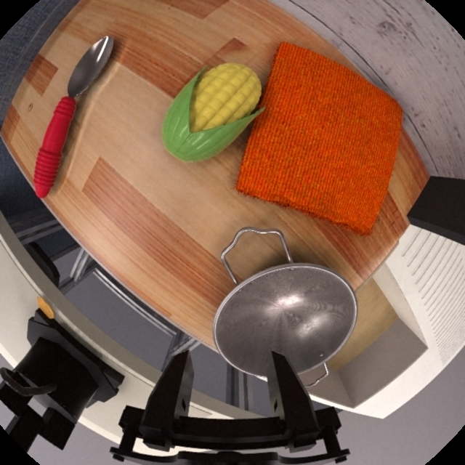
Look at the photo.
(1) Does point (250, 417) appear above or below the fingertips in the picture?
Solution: Below
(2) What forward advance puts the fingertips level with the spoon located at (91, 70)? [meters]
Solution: 0.06 meters
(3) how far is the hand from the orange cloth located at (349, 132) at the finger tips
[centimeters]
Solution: 16 centimeters
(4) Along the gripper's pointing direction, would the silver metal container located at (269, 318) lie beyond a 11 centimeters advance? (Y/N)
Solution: N
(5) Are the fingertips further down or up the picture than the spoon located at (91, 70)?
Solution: Down
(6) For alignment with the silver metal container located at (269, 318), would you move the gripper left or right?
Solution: Right
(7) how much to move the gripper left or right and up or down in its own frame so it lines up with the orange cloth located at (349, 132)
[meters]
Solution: Right 0.08 meters; up 0.14 meters
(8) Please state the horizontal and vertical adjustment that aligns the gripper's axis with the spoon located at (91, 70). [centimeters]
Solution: Left 11 centimeters; up 20 centimeters
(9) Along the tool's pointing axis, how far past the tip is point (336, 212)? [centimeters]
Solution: 4 centimeters
